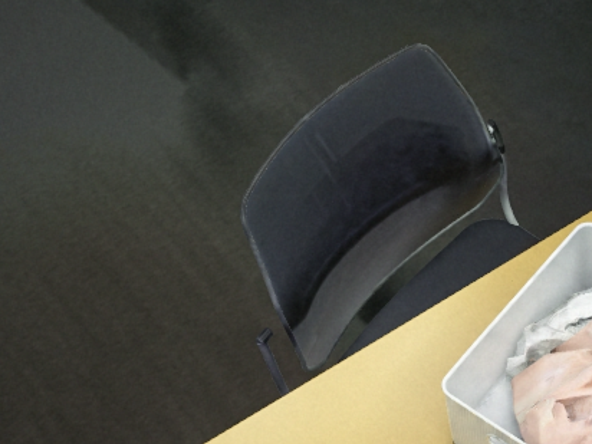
(1) Can you tell how far the surface at [591, 382] is from the camera in m? Number only.
Solution: 4.16
(2) Need depth of the surface at [390, 308] from the camera. Use m. Number only.
Solution: 4.66
(3) Can you tell how far the chair at [413, 99] is from the camera in m? Number only.
Solution: 4.48
(4) Find the distance between the surface at [509, 342] and the white plastic bin at [479, 370]. Use m. Number only.
Solution: 0.08
(5) From the camera, how far is the white plastic bin at [479, 370] in m? Number only.
Solution: 4.21
(6) Let me know the depth of the surface at [368, 364]. Use m. Number only.
Solution: 4.33
(7) The surface at [562, 357] is how far from the camera in m? Number only.
Solution: 4.22
